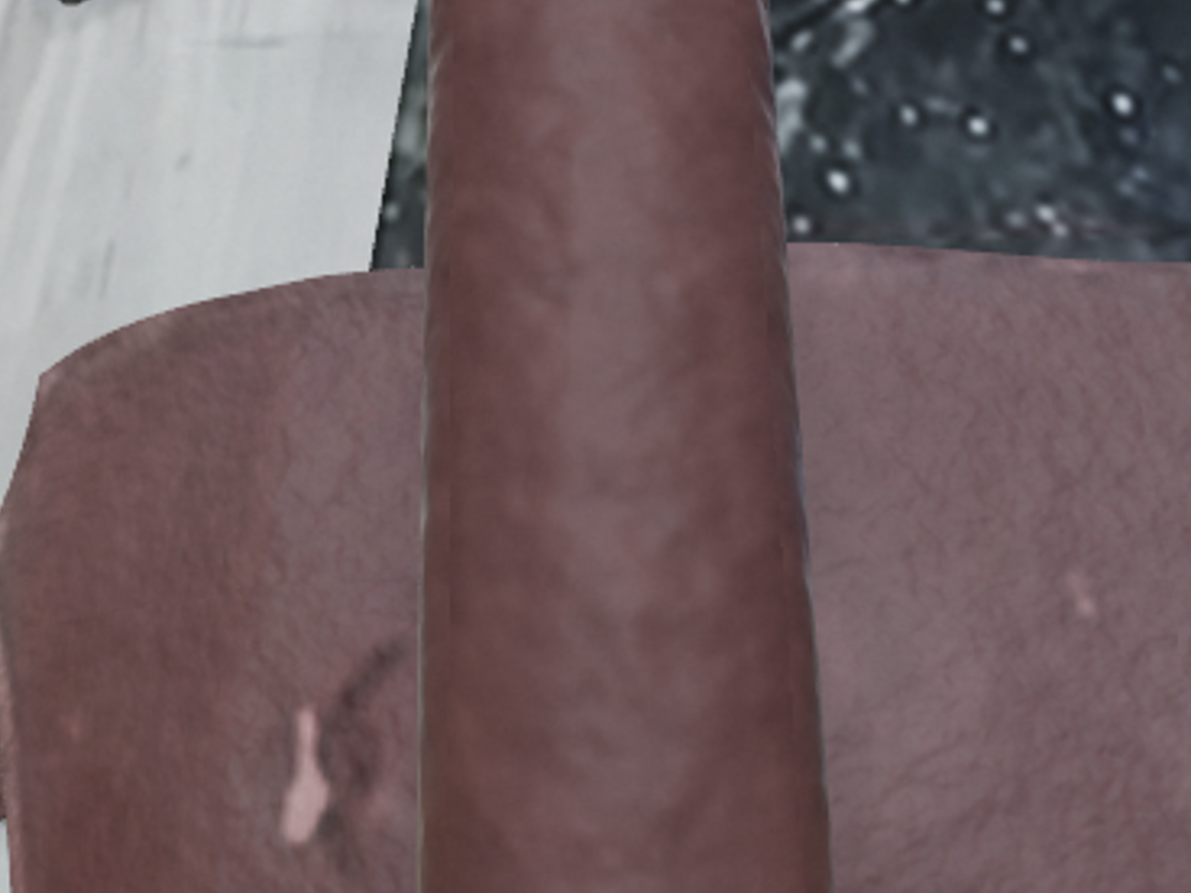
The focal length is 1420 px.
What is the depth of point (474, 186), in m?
0.086
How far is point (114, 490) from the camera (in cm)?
15.4
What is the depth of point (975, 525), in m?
0.136
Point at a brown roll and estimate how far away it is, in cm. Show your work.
Location: (600, 318)
Edge pixels: (420, 407), (798, 407)
Apparent span = 798 − 420 = 378 px
Real span ≈ 2.2 cm
Depth = focal length × real span ÷ apparent span = 1420 × 2.2 ÷ 378 = 8.3 cm
